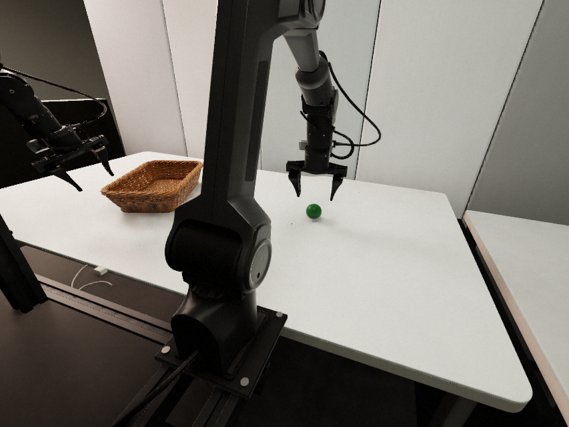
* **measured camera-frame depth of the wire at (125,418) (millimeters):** 247
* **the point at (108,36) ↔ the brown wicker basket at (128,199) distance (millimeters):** 930
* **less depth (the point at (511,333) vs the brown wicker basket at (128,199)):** point at (511,333)
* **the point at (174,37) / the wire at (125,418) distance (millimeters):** 1212
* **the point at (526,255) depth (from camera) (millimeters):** 550
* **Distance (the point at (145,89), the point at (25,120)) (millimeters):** 769
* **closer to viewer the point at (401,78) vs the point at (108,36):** point at (401,78)
